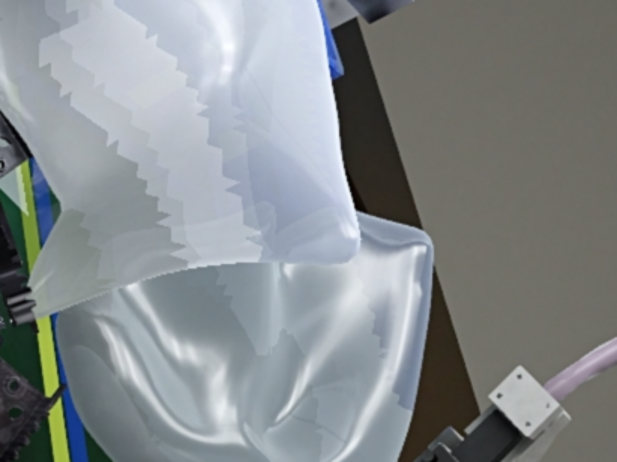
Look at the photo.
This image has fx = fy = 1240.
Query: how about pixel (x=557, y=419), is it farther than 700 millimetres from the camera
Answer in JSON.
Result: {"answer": false}
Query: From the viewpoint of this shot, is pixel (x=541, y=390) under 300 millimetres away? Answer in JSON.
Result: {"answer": false}
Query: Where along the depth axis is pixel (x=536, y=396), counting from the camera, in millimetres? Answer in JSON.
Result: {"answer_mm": 398}
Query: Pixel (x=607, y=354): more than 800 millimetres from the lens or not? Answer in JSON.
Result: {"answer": false}
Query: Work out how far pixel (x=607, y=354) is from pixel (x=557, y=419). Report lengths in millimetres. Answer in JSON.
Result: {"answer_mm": 35}
